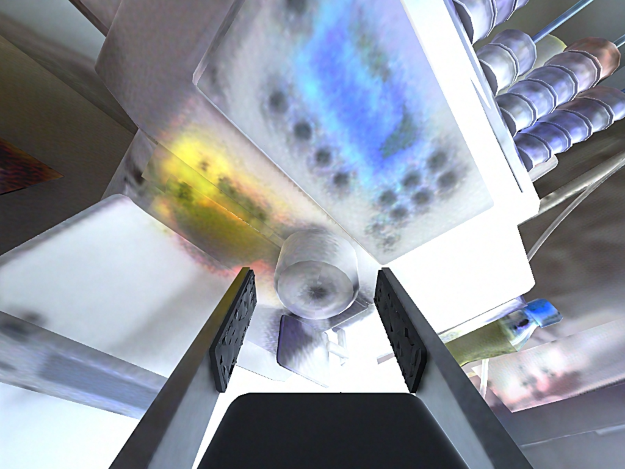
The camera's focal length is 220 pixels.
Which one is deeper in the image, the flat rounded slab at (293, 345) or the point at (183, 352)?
For the point at (183, 352) versus the flat rounded slab at (293, 345), the deeper object is the flat rounded slab at (293, 345).

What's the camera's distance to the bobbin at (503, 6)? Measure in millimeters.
From the lens, the bobbin at (503, 6) is about 85 mm away.

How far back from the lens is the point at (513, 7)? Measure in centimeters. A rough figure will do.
Seen from the camera, the point at (513, 7) lies at a depth of 9 cm.

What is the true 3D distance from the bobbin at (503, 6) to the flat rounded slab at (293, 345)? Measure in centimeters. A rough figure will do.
Between the bobbin at (503, 6) and the flat rounded slab at (293, 345), the distance is 20 cm.

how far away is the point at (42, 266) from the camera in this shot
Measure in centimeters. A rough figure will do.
The camera sees the point at (42, 266) at a depth of 8 cm.

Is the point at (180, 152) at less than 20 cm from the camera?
Yep

